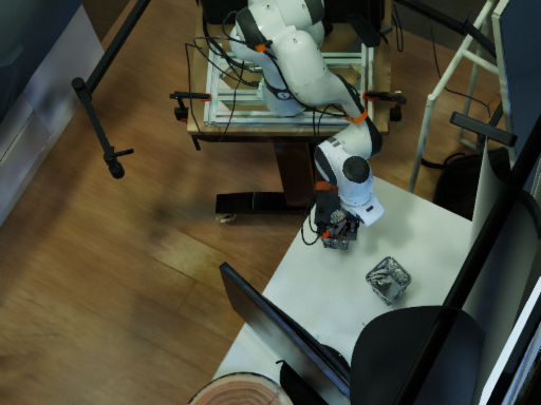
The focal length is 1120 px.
How far is the grey mesh organiser near (342, 243) away from point (505, 34)? Answer: That's roughly 2.9 ft.
Tell me the distance from the camera to the grey mesh organiser near (342, 243). Answer: The depth is 10.6 ft.
How much distance separates the camera from point (291, 295)? Answer: Looks like 10.5 ft.
Say the depth of point (238, 45). Answer: 9.8 ft from the camera.
